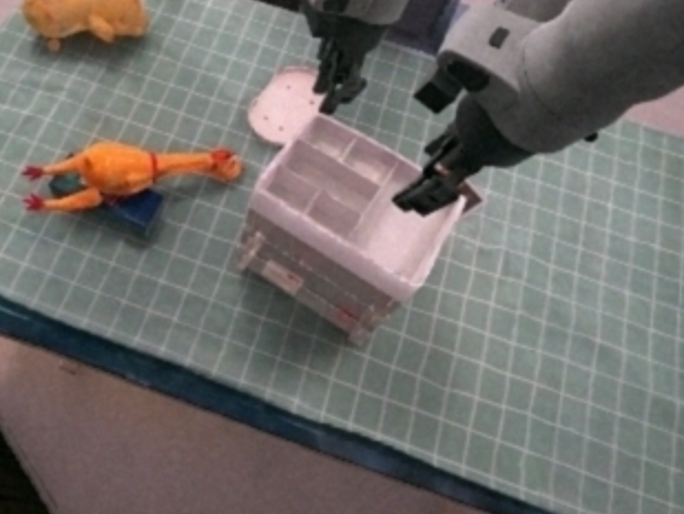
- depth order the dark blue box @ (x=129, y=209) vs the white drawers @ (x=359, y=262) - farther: The dark blue box
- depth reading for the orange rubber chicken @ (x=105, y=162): 82.4 cm
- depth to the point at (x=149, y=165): 87.4 cm
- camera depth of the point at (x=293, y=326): 90.6 cm
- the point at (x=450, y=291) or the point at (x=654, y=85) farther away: The point at (x=450, y=291)
